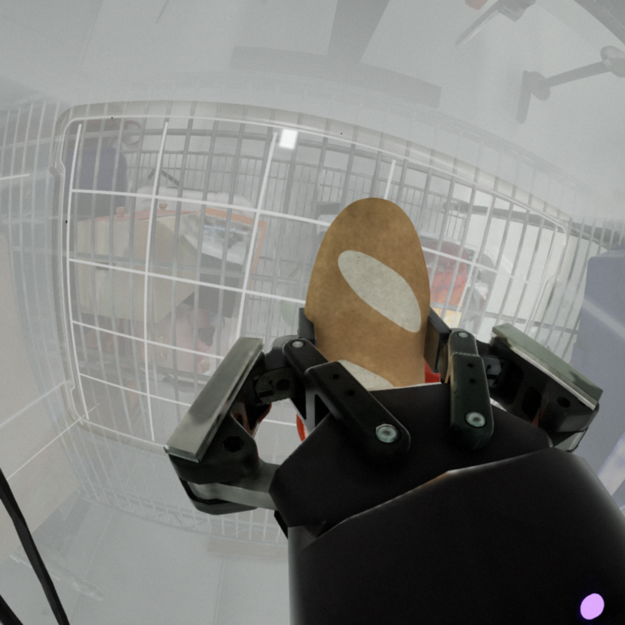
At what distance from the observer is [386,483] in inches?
2.52

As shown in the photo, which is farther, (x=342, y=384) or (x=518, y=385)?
(x=518, y=385)

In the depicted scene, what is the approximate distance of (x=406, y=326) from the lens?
0.14 meters

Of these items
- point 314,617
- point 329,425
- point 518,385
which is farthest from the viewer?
point 518,385

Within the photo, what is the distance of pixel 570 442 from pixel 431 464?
0.203 feet

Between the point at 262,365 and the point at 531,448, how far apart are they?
93mm

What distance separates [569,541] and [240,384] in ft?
0.30

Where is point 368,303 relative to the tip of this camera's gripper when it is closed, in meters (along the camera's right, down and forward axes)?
(-0.004, -0.007, -0.042)

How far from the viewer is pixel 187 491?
0.244ft

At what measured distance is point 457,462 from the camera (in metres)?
0.07

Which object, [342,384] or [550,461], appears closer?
[550,461]

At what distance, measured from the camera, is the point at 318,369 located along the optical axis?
0.10 m

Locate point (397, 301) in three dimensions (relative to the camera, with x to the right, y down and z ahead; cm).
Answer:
(3.6, -0.5, 13.0)

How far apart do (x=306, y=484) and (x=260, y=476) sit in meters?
0.01

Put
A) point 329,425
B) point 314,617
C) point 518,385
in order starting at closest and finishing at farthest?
point 314,617
point 329,425
point 518,385

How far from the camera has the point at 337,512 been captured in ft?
0.19

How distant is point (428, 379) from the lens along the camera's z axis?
0.22 metres

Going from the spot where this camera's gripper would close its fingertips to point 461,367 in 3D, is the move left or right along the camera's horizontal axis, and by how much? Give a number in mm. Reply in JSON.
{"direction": "right", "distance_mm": 22}

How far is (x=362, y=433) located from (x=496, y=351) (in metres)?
0.08

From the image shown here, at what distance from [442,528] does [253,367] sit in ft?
0.28

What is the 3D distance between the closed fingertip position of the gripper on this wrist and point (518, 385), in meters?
0.09

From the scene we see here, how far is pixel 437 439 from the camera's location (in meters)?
0.07

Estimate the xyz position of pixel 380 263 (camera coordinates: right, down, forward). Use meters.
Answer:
(0.028, -0.020, 0.127)

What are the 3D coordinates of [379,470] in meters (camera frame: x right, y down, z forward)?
(0.016, 0.038, 0.067)

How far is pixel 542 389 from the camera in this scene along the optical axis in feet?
0.30
